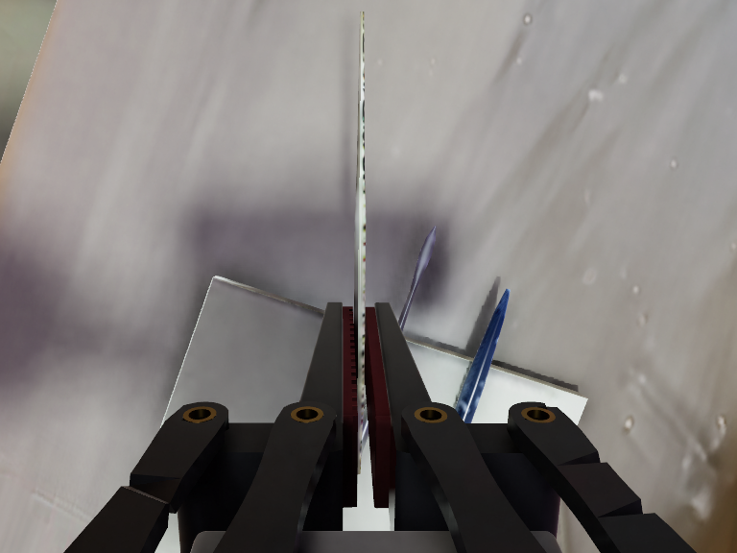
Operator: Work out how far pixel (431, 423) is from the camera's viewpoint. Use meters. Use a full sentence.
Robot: Pixel (431, 423) is at a depth of 0.12 meters.
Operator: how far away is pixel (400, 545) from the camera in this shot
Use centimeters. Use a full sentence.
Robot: Pixel (400, 545) appears at a camera distance of 9 centimeters.
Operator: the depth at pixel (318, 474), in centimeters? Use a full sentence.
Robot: Looking through the camera, pixel (318, 474) is about 11 centimeters away.
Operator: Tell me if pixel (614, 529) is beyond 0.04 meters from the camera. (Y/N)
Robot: Y
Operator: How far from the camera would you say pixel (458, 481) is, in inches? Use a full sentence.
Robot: In camera coordinates, pixel (458, 481) has a depth of 4 inches.
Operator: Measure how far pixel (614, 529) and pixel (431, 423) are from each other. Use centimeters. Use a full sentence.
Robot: The actual distance between pixel (614, 529) and pixel (431, 423) is close to 4 centimeters.
